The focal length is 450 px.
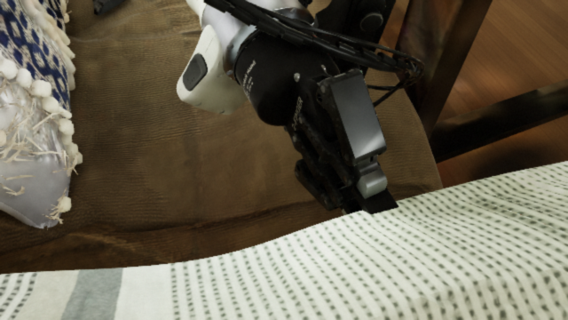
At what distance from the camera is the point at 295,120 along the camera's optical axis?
35.9 centimetres

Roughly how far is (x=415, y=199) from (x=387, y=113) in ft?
0.844

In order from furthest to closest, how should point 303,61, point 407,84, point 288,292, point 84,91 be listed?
point 84,91 → point 407,84 → point 303,61 → point 288,292

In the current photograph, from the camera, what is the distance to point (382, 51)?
1.432 meters

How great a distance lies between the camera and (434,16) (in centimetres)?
65.5

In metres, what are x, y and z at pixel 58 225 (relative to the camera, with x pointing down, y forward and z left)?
(0.065, 0.449, 0.226)

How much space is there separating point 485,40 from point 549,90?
15.00 inches

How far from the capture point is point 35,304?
8.62 inches

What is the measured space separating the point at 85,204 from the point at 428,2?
0.535m

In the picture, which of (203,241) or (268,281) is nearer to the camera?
(268,281)

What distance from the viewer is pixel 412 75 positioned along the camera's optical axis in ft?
1.417

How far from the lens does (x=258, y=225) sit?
45.9 cm

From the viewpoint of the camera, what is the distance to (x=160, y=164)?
50.8 centimetres

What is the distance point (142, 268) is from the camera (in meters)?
0.255

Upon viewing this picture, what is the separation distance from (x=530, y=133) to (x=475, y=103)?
16.7 cm

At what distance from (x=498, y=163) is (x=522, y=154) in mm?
83

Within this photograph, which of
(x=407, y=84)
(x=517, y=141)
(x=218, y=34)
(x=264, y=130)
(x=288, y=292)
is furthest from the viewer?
(x=517, y=141)

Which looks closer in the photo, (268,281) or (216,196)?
(268,281)

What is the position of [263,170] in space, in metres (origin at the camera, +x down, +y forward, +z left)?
(0.011, 0.503, 0.023)

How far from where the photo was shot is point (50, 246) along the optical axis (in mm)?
434

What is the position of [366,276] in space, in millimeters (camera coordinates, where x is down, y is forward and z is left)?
(60, 231, -42)

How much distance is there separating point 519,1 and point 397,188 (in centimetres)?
155.0

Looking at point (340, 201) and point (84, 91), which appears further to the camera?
point (84, 91)
